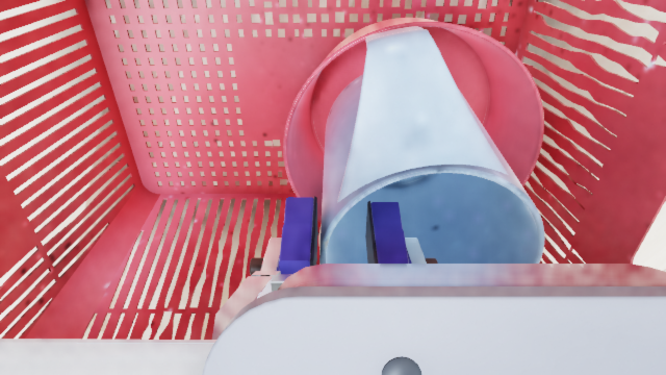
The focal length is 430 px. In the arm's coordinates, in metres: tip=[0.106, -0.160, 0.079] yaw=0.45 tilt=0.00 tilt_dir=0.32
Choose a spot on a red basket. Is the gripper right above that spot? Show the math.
Red basket: pixel (273, 60)
Spot straight below the gripper: (339, 124)
Gap right in the image ≈ -0.034 m
Gap up in the image ≈ 0.030 m
Image right, in the arm's axes = (cos(yaw), sin(yaw)) = (cos(0.45), sin(0.45)) = (0.900, 0.435)
Image up, in the arm's axes = (-sin(yaw), cos(yaw)) = (-0.435, 0.900)
Move = gap right × image right + gap up × image up = -0.034 × (0.900, 0.435) + 0.030 × (-0.435, 0.900) = (-0.044, 0.012) m
Goal = tip + move = (0.106, -0.160) + (-0.044, 0.012) = (0.062, -0.148) m
Length of the move = √((-0.044)² + 0.012²) = 0.046 m
Lined up (within 0.02 m)? 0.046 ≥ 0.02, so no
